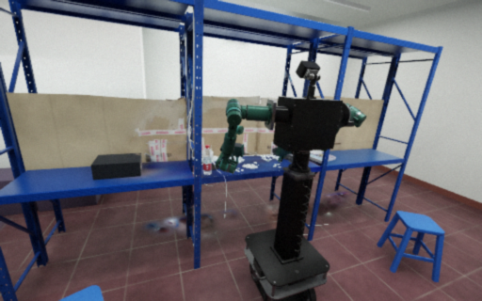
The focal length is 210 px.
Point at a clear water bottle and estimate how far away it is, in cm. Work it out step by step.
Position in the image: (207, 155)
Endpoints: (207, 148), (207, 174)
Size in pixels = 174 − 148 = 26 px
True size ≈ 20.1 cm
Depth = focal length × true size ÷ size in pixels = 210 × 20.1 ÷ 26 = 162.3 cm
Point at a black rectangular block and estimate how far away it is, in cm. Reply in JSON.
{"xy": [112, 165], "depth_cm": 144.4}
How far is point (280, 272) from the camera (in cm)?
136.0
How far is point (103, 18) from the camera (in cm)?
173.8
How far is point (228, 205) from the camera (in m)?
2.784
